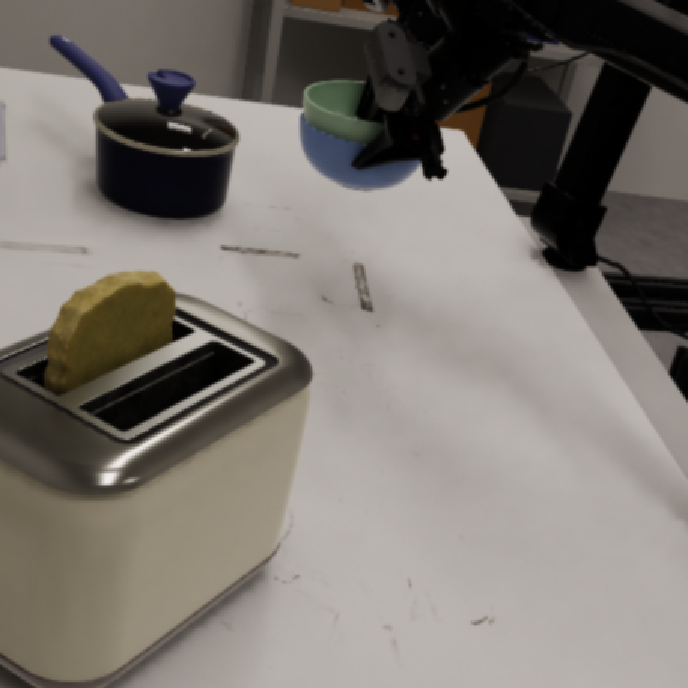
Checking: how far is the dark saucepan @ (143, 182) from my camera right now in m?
About 1.4 m.
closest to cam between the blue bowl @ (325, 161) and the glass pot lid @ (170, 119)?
The blue bowl.
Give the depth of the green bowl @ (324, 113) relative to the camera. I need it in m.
About 1.2 m.
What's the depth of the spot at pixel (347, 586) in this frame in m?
About 0.9 m.
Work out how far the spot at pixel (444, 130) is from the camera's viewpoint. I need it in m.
About 1.9 m.
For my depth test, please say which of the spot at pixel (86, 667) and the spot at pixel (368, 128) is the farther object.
The spot at pixel (368, 128).
